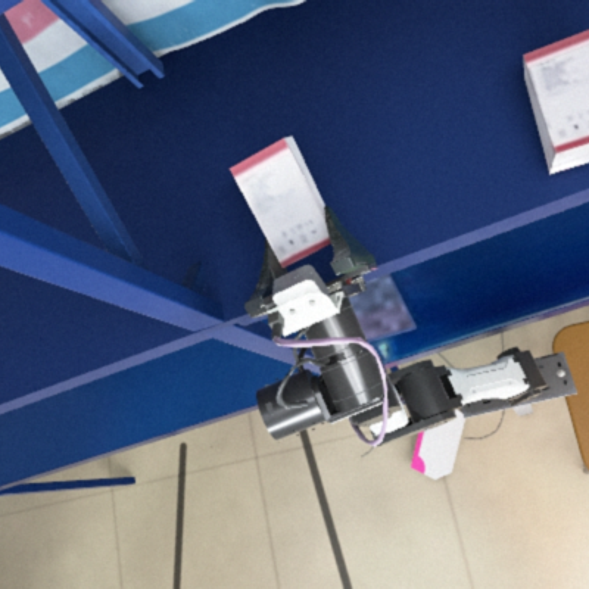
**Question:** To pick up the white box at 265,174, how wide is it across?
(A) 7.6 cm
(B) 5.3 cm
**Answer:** A

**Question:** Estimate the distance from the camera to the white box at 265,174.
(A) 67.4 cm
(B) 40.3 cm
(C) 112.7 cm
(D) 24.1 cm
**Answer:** A

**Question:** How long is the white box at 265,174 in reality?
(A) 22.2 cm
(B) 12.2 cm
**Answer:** B

